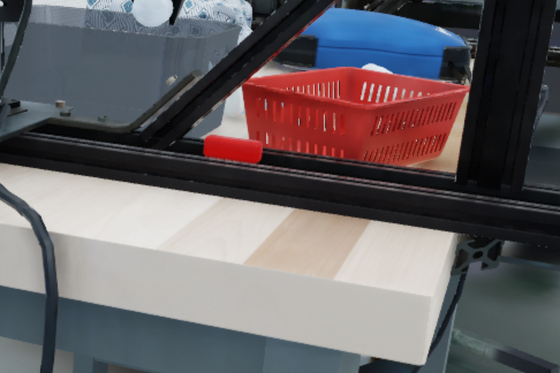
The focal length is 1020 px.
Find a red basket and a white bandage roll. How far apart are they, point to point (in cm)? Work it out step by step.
Red basket: pixel (445, 107), depth ≈ 74.6 cm
White bandage roll: pixel (159, 10), depth ≈ 76.5 cm
Gap in the image plane ≈ 22.2 cm
Depth gap = 76.5 - 74.6 = 1.9 cm
Total distance = √(gap in the image plane² + depth gap²) = √(22.2² + 1.9²) = 22.3 cm
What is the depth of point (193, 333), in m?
0.564
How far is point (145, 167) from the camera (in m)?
0.658
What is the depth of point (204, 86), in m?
0.672
